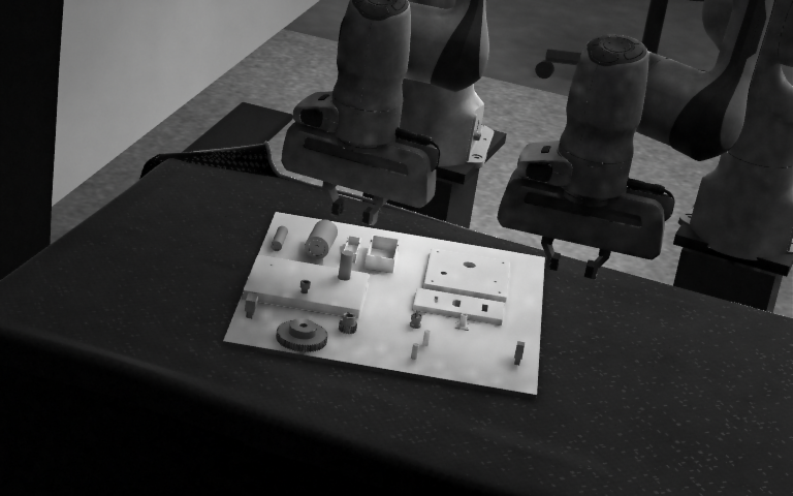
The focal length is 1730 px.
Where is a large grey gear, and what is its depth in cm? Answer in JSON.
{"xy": [290, 334], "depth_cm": 209.9}
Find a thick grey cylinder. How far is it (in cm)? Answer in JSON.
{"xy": [317, 238], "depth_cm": 230.0}
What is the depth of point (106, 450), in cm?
205.4
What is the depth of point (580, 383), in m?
2.124
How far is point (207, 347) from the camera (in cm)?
207.5
